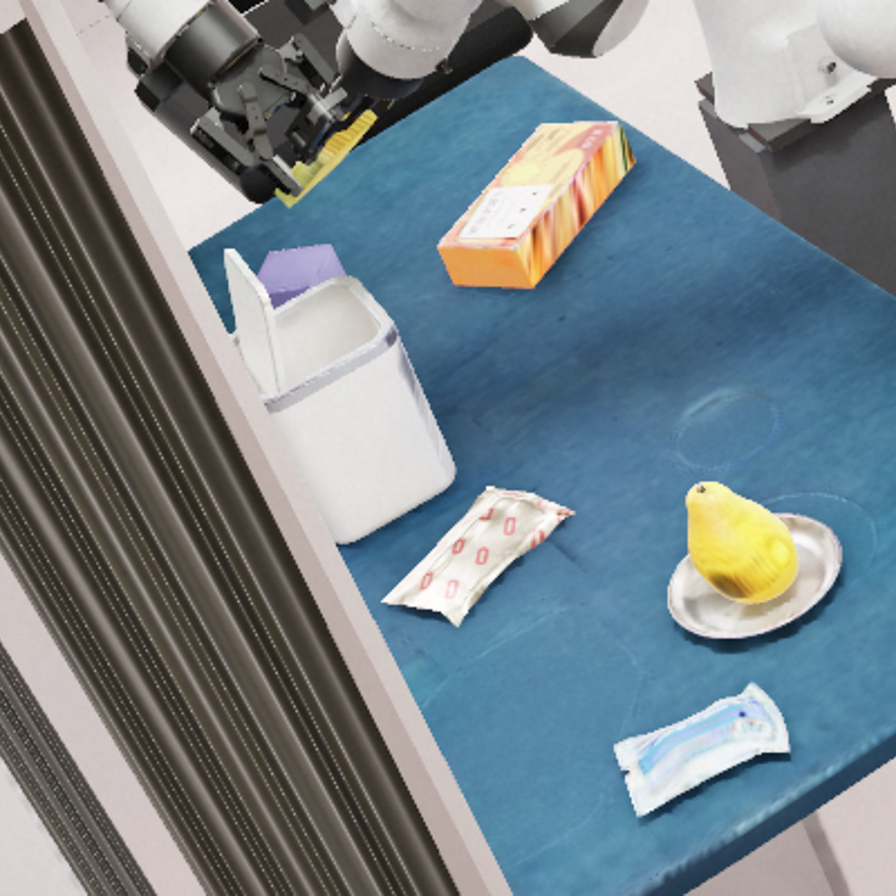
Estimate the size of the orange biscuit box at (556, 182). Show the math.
Physical span: about 21.5 cm
Edges: (468, 286), (608, 123)
Span in the image = sqrt((608 - 468)^2 + (286 - 123)^2) = 215 px
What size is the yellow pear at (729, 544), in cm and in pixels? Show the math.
Physical span: about 9.5 cm
Edges: (687, 522), (795, 578)
Span in the image = sqrt((795 - 687)^2 + (578 - 522)^2) = 122 px
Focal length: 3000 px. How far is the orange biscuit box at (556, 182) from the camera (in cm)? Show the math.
Depth = focal length * physical span / span in the image = 3000 * 21.5 / 215 = 300.0 cm
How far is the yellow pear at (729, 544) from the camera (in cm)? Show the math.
Depth = focal length * physical span / span in the image = 3000 * 9.5 / 122 = 233.6 cm
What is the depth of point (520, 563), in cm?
248.6
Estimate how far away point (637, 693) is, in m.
2.30
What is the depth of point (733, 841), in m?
2.14
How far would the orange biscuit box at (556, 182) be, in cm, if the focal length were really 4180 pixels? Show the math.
Depth = focal length * physical span / span in the image = 4180 * 21.5 / 215 = 418.0 cm
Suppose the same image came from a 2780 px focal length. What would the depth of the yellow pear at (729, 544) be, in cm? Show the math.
Depth = focal length * physical span / span in the image = 2780 * 9.5 / 122 = 216.5 cm
